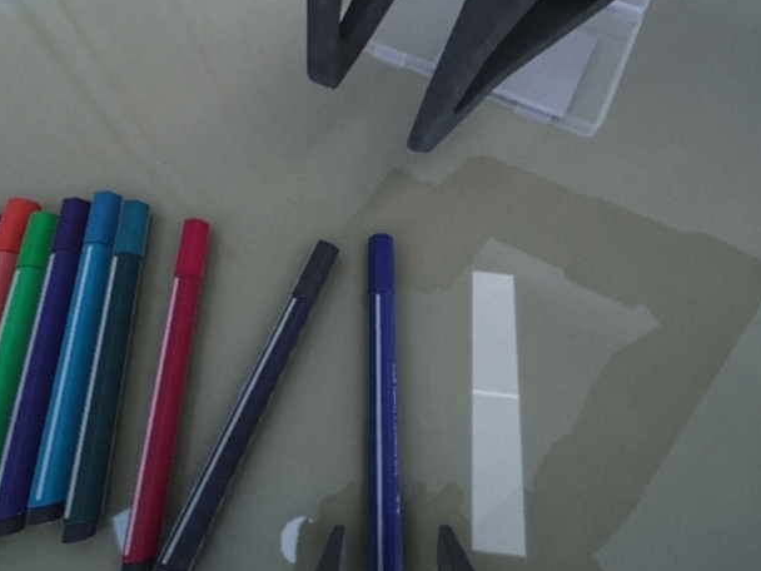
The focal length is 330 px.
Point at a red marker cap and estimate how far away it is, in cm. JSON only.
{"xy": [194, 267], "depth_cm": 14.0}
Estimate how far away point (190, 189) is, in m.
0.17
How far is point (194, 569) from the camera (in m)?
0.11
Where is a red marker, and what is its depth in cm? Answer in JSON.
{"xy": [157, 456], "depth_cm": 11.5}
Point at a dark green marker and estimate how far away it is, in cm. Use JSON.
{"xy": [93, 486], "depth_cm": 11.3}
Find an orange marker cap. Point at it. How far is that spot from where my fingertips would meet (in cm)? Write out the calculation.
Where the fingertips would meet: pixel (391, 536), depth: about 9.8 cm
Orange marker cap: pixel (18, 217), depth: about 14.7 cm
Forward = object depth - fingertip depth = 14.7 - 9.8 = 4.9 cm
Right of the fingertips: about -16.4 cm
Down from the fingertips: about -10.3 cm
Distance = sqrt(forward^2 + right^2 + down^2) = sqrt(4.9^2 + (-16.4)^2 + (-10.3)^2) = 20.0 cm
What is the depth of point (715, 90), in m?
0.19
